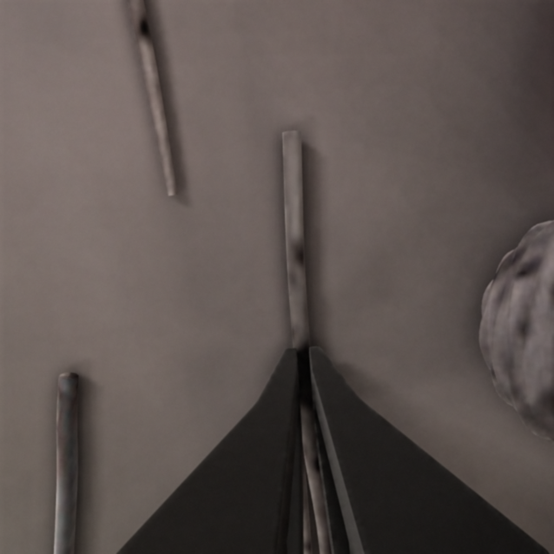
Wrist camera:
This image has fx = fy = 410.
How far is the thin stick @ column 159, row 113 from me, looking through this camera? Use inches. A rough figure will do. Say it as you would aloud.
=> Four inches.
